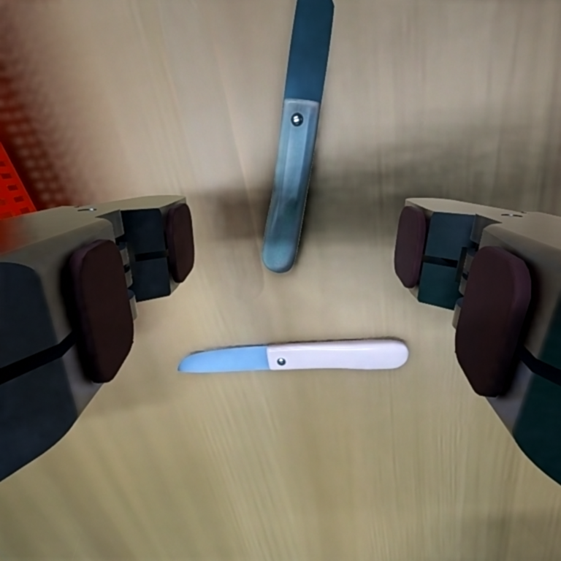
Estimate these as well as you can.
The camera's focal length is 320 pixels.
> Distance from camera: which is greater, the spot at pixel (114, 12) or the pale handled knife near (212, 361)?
The pale handled knife near (212, 361)
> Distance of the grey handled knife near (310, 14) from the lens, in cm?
Approx. 16 cm
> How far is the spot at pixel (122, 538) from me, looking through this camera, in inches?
Approx. 14 in
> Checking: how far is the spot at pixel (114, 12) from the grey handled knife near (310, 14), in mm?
Approx. 104 mm
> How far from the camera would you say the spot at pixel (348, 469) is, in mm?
Approx. 282 mm
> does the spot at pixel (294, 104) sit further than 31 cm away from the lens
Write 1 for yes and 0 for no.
0
